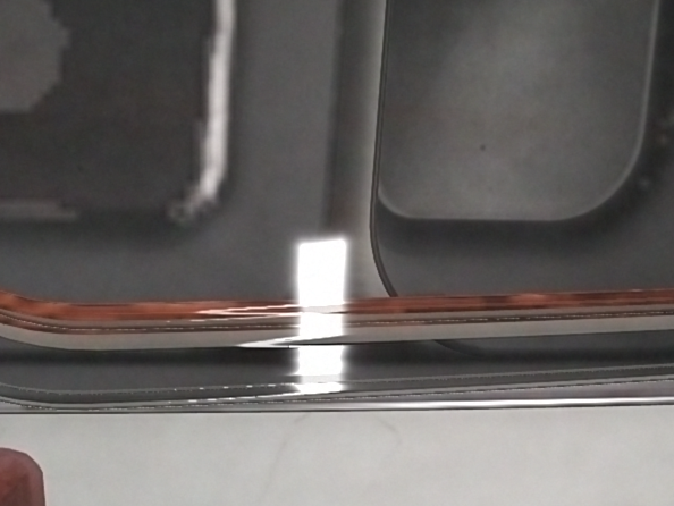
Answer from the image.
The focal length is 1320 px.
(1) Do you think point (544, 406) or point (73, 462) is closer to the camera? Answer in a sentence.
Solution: Between point (544, 406) and point (73, 462), the one that comes first in depth is point (544, 406).
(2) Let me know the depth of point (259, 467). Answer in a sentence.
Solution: Point (259, 467) lies at roughly 253mm from the camera.
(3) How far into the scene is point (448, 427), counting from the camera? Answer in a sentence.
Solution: Point (448, 427) has a depth from the camera of 261mm.
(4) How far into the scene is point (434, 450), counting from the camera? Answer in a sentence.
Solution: Point (434, 450) has a depth from the camera of 261mm.
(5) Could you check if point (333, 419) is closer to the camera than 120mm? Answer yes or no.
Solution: no
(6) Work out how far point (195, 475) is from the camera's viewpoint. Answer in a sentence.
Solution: From where the picture was taken, point (195, 475) is about 251mm away.
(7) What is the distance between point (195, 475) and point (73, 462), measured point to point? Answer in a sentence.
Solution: Going straight from point (195, 475) to point (73, 462) covers 23mm.
